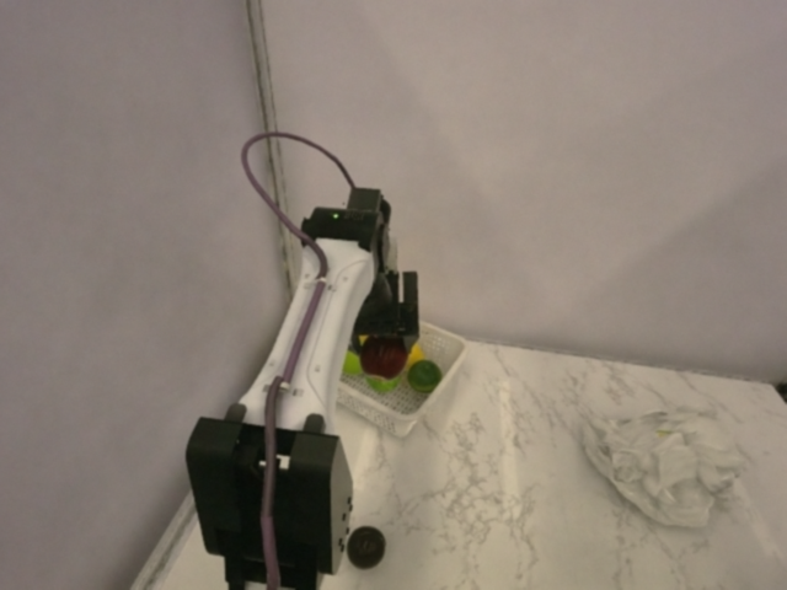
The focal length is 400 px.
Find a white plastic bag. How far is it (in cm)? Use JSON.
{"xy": [695, 445], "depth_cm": 62.8}
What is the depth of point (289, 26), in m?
0.704
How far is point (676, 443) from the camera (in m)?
0.625
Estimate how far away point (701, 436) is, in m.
0.629
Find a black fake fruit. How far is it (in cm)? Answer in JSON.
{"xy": [364, 538], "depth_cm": 57.2}
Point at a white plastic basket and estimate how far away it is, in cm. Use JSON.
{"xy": [396, 424], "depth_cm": 72.9}
